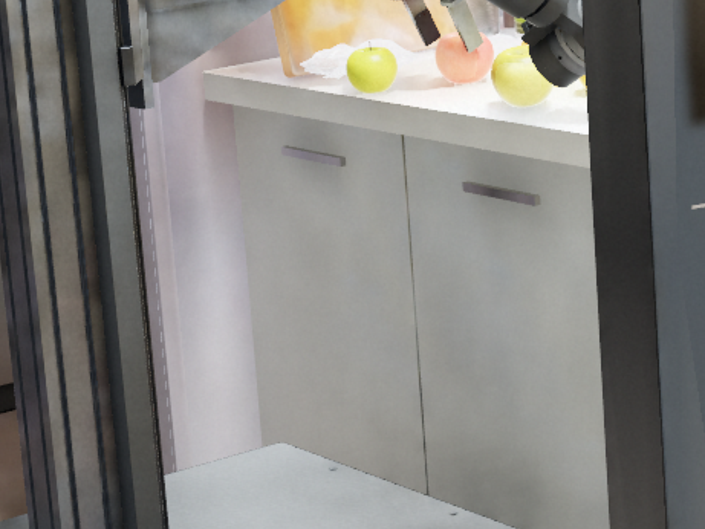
[INFO] the point at column 60, row 457 distance to camera: 9.3 ft
[INFO] distance from the point at column 320, row 367 to the green apple at column 383, row 74: 1.6 ft
[INFO] Euclidean distance the point at column 324, row 427 to the point at column 170, row 511: 1.5 ft
[INFO] the point at column 569, row 116 to the point at column 60, row 457 dist: 2.4 ft
[INFO] Distance (the point at column 444, row 14, the point at column 508, row 225): 1.8 ft
[INFO] the point at column 170, row 511 depth (from camera): 10.3 ft
[INFO] distance from camera to the point at column 508, row 225: 10.3 ft
[INFO] the point at column 569, row 116 z distance from camera: 9.9 ft
